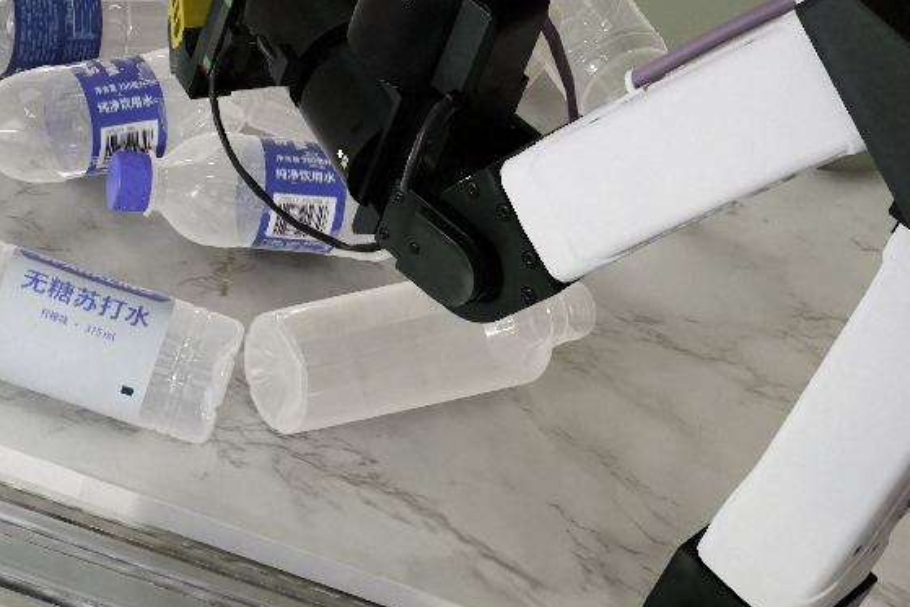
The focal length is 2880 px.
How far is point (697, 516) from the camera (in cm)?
140.0
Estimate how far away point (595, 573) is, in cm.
135.4
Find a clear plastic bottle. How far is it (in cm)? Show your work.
Position in the image: (132, 344)
Edges: (39, 391), (80, 268)
Size in pixels = √((80 − 39)² + (391 − 268)²) = 130 px
Actual size ≈ 5.9 cm
Distance from the camera = focal length × actual size ÷ size in pixels = 2880 × 5.9 ÷ 130 = 130.7 cm
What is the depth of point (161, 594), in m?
1.276
